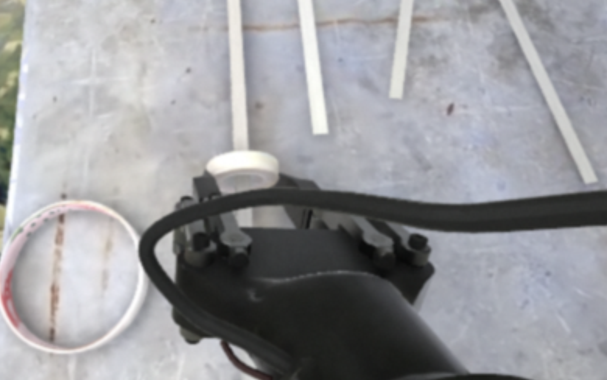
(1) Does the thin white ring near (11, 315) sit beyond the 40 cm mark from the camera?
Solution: no
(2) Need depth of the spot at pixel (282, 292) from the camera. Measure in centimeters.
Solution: ~12.8 cm
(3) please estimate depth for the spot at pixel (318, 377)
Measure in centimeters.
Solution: ~10.0 cm
